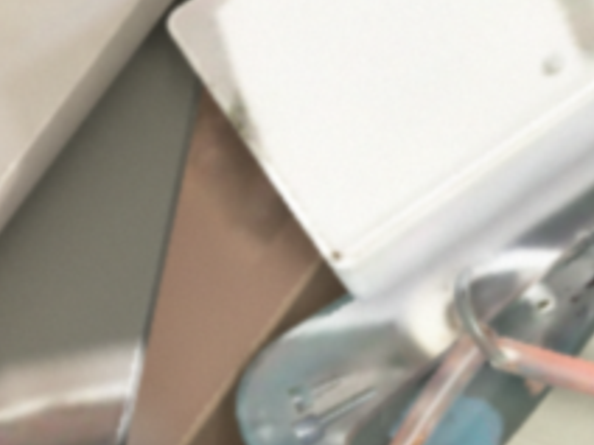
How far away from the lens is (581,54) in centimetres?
102.0

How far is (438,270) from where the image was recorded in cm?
105.6

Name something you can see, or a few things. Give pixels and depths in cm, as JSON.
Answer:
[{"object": "white junction box", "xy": [477, 71], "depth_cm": 102.4}, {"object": "copper wire", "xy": [410, 443], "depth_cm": 104.1}]

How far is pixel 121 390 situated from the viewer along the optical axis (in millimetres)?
1090

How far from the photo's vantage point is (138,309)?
1.094m

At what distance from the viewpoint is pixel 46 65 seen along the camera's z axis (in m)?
1.087

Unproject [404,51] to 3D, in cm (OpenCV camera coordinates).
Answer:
(3.1, -4.9, 103.1)

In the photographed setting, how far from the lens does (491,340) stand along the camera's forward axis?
104.5 centimetres

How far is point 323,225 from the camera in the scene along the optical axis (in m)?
1.019

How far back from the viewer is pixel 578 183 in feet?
3.462

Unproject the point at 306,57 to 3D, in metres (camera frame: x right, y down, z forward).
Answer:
(0.003, -0.048, 1.036)
